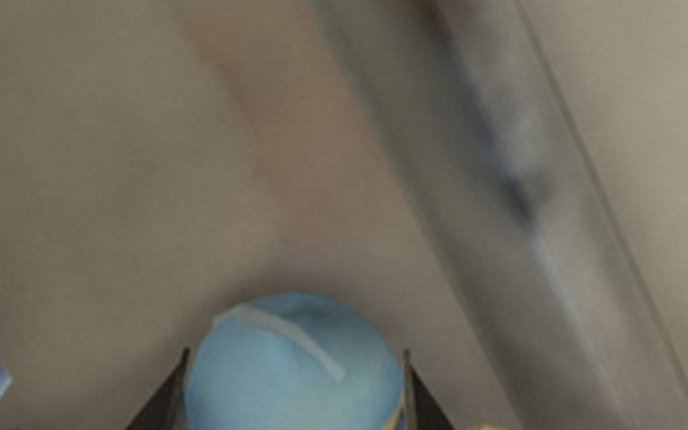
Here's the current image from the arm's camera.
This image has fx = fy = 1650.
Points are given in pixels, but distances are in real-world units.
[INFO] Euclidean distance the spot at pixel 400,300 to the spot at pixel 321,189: 0.7 in.
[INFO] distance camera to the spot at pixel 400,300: 7.7 in.
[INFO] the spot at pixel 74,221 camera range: 7.2 in.
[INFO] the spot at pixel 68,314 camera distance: 7.4 in.
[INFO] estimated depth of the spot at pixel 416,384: 7.0 in.
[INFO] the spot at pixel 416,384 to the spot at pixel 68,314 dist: 1.6 in.
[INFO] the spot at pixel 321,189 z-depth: 7.4 in.
